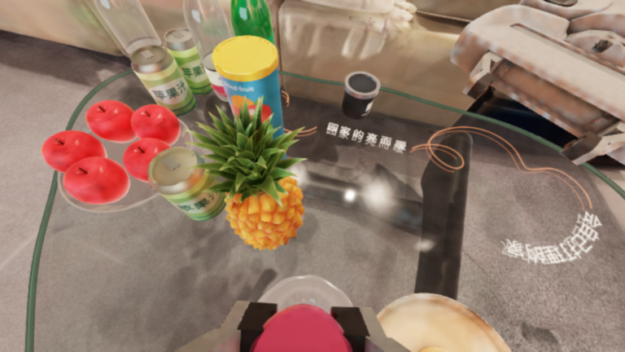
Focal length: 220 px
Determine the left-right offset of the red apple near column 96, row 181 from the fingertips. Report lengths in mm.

left: 289mm

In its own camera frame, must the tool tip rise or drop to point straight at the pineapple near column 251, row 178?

up

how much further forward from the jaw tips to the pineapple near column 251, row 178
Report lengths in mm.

121mm

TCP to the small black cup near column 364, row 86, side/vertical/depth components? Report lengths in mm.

right: 109mm, then up: 228mm, then forward: 343mm

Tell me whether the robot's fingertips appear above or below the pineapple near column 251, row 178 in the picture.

below

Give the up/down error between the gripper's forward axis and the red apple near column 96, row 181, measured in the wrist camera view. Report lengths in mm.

up: 48mm

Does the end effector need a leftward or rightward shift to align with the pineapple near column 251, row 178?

left

